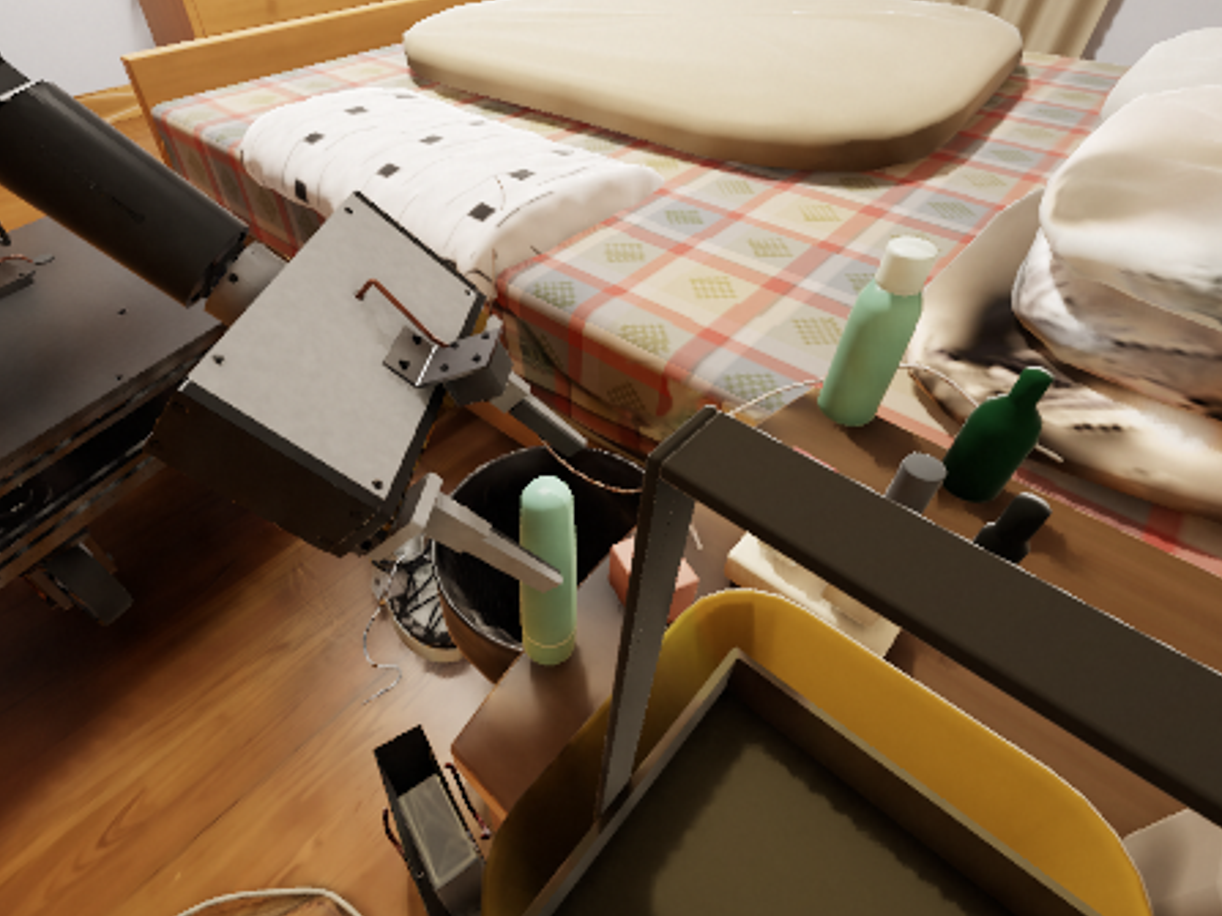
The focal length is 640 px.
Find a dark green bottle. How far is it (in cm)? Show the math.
Position in the image: (980, 452)
Opposite edges: (954, 495), (1046, 371)
Apparent size = sqrt((1046 - 954)^2 + (495 - 371)^2) = 154 px
True size ≈ 11.5 cm
Distance = focal length * true size / apparent size = 640 * 11.5 / 154 = 47.8 cm
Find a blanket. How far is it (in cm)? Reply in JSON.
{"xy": [389, 132], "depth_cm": 112.3}
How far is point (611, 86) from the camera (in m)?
1.197
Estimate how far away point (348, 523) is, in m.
0.239
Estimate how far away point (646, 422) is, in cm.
82.2
